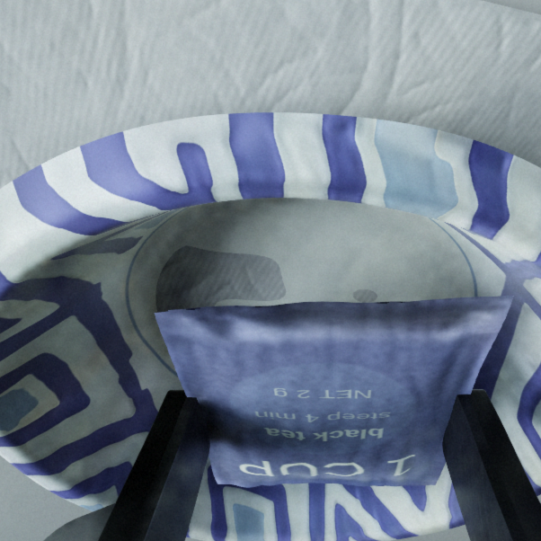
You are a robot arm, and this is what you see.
Prompt: From the camera, how far is point <410, 449>, in cm? Roughly is fine. Digits only.
Response: 10

Prompt: Pick the nearer of point <263, 342> and point <86, 180>.
Response: point <86, 180>

Prompt: Give me the direct distance from the blue packet at <282, 403> to point <86, 180>. Answer in cm. Roughly is fine. Digits only.
Response: 6

Prompt: From the camera, how far is the blue packet at <282, 403>, in cm? Roughly is fine. Digits only.
Response: 9

Prompt: i need the depth for point <373, 439>
Answer in cm. Roughly is fine. Digits only.
Response: 10

